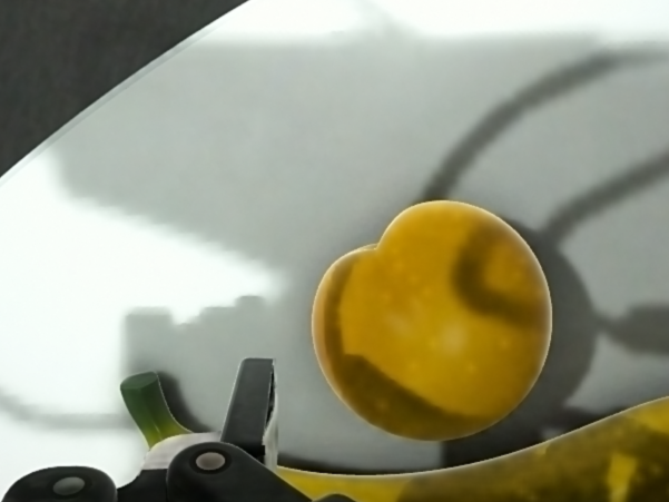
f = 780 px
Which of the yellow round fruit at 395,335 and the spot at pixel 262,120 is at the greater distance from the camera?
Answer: the spot at pixel 262,120
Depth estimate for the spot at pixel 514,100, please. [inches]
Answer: approximately 8.5 inches
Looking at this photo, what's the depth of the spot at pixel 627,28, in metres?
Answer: approximately 0.210 metres
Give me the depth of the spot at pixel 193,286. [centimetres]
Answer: approximately 22.8 centimetres
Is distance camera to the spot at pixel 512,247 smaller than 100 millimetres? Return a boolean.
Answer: false
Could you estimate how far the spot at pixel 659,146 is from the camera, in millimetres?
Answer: approximately 219 millimetres
